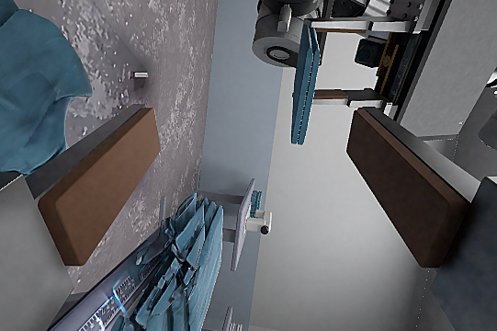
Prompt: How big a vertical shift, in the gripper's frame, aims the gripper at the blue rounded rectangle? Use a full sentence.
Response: In the end effector frame, the vertical misalignment between the approach axis and the blue rounded rectangle is 0.2 inches up.

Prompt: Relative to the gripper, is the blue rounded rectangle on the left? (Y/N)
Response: N

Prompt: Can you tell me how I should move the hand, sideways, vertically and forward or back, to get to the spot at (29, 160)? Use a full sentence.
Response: From the current fingertip position, the spot at (29, 160) is reached by moving 7.0 inches left, 2.8 inches down and 4.1 inches forward.

